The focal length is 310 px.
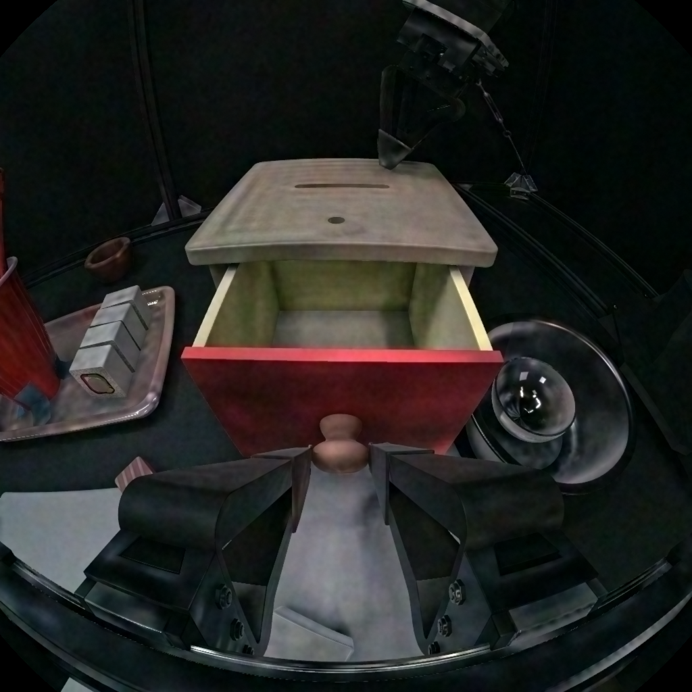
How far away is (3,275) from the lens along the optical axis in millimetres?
122

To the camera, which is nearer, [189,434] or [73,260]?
[189,434]

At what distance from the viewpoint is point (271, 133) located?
33.6 cm

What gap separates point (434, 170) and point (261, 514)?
0.245 meters

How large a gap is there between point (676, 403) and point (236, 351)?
321 millimetres

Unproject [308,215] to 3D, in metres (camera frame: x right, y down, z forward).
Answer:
(-0.019, -0.065, 0.146)

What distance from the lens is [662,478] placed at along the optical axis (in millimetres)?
141

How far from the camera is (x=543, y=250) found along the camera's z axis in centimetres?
31.4

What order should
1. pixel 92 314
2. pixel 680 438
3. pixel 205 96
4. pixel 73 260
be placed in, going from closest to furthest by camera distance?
pixel 680 438
pixel 92 314
pixel 205 96
pixel 73 260

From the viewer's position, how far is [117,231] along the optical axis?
1.165 feet

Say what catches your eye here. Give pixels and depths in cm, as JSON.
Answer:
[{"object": "small reddish brown bowl", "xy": [113, 253], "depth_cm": 31.8}, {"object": "wooden box", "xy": [372, 267], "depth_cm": 20.7}, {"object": "white block", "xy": [125, 317], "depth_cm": 20.1}, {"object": "small shiny metal bowl", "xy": [531, 409], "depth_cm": 18.9}]

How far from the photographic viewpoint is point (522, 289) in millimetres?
288

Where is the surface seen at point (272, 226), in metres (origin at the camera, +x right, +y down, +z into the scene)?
(-0.035, -0.058, 0.139)

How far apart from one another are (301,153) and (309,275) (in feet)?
0.887

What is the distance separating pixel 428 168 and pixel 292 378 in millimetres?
203

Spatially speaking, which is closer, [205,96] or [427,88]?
[205,96]

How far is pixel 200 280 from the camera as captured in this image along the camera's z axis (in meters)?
0.293

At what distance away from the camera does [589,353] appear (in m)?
0.170
